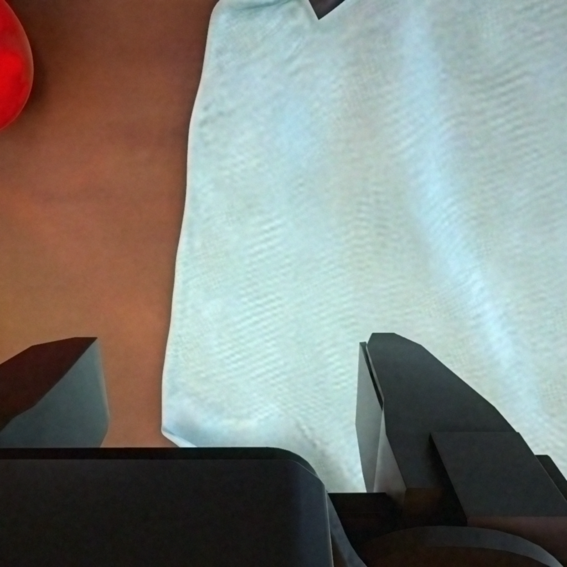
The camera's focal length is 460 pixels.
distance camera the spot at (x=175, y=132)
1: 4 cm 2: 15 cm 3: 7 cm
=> 2
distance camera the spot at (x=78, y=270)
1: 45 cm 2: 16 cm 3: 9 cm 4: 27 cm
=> 2
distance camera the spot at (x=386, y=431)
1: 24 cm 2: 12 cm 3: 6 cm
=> 3
